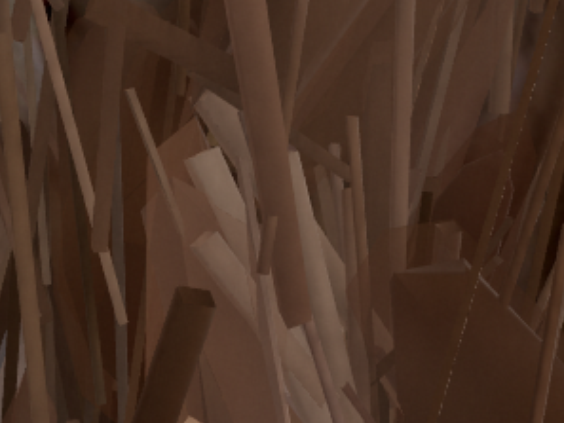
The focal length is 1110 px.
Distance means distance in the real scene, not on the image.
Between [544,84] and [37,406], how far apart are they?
0.060m

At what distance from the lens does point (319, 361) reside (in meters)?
0.062

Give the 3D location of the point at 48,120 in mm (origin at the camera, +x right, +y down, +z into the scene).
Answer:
(-17, -7, 80)

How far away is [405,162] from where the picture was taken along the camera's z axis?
0.074m

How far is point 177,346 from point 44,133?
2.32 inches

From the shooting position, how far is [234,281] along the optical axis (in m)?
0.062

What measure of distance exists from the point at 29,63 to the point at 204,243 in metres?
0.025

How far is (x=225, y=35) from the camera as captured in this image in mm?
62

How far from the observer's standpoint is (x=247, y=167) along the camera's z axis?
6.4 centimetres

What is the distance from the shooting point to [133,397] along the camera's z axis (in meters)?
0.073

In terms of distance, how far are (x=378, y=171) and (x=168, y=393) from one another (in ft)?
0.176

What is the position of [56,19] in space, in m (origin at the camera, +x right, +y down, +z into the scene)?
(-0.014, -0.012, 0.071)

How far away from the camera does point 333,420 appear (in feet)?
0.206

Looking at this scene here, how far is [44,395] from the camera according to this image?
0.067 m

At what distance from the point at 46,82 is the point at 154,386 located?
0.191 ft

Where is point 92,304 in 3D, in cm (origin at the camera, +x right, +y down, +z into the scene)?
(-1.2, 0.6, 7.2)

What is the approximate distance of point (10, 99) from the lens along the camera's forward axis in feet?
0.208

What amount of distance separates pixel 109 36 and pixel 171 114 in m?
0.022
